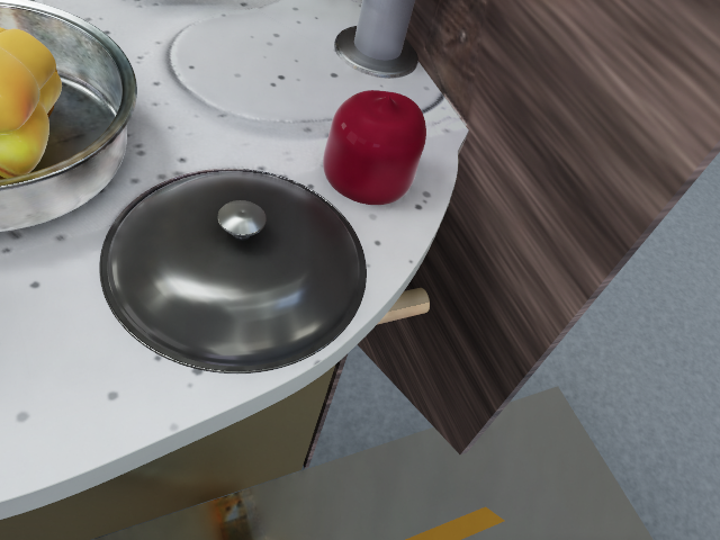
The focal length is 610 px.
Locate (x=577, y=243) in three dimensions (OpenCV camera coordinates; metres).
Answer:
(0.089, -0.011, 0.247)

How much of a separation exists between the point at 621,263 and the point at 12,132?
216mm

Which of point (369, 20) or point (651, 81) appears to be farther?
point (369, 20)

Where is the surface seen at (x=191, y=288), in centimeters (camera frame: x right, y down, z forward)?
(-5.4, 0.6, 19.8)

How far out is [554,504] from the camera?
775mm

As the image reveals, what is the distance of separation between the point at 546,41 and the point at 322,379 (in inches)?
15.23

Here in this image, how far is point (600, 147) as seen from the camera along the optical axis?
22.7cm

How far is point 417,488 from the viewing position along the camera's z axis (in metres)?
0.755

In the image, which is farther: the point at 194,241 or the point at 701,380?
the point at 701,380

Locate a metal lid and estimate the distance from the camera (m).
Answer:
(282, 252), 0.213 m

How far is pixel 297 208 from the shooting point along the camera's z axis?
8.99 inches

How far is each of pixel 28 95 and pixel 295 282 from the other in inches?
4.06

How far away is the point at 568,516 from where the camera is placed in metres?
0.769

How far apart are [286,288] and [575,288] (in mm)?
124

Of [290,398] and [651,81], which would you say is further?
[290,398]

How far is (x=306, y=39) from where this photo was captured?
0.321 m

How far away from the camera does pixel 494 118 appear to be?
280 mm

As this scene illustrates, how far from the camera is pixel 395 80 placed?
31.4 cm
